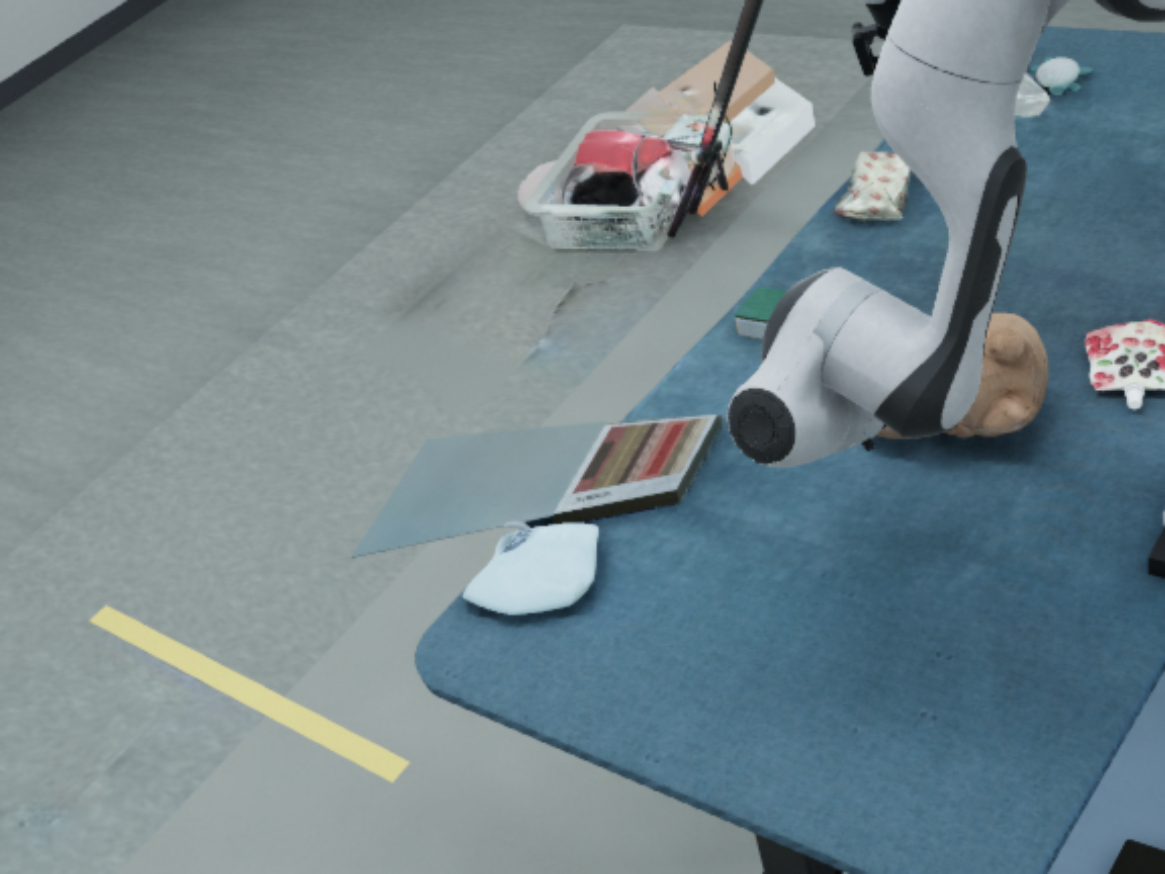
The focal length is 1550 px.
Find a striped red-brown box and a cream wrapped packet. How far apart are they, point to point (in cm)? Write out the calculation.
Striped red-brown box: pixel (545, 458), depth ≈ 188.5 cm
Cream wrapped packet: pixel (872, 179), depth ≈ 217.4 cm
Difference in the image plane ≈ 61.2 cm
Depth difference = 217.4 - 188.5 = 28.9 cm
Straight-line distance = √(difference in the image plane² + depth difference²) = √(61.2² + 28.9²) = 67.7 cm
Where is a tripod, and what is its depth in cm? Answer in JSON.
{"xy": [706, 160], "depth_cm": 338.1}
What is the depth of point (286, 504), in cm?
323.5
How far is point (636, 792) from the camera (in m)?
2.42
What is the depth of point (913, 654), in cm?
152.6
